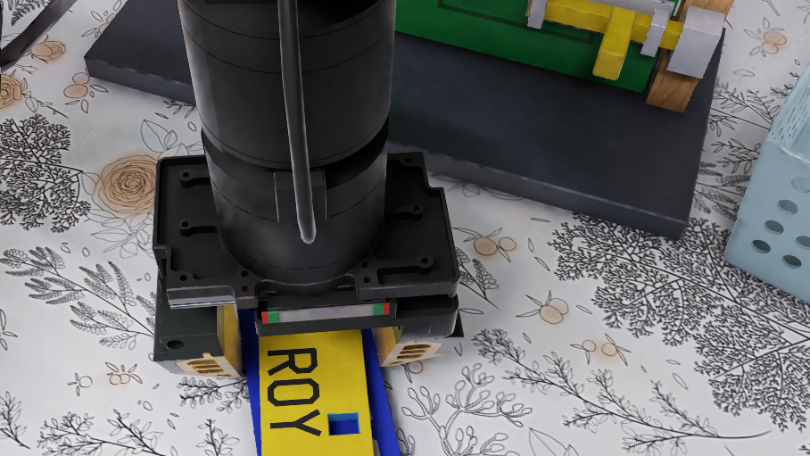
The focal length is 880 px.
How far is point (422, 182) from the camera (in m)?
0.32
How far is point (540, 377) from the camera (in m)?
0.39
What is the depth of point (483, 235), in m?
0.44
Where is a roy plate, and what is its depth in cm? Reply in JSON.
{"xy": [308, 373], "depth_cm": 37.5}
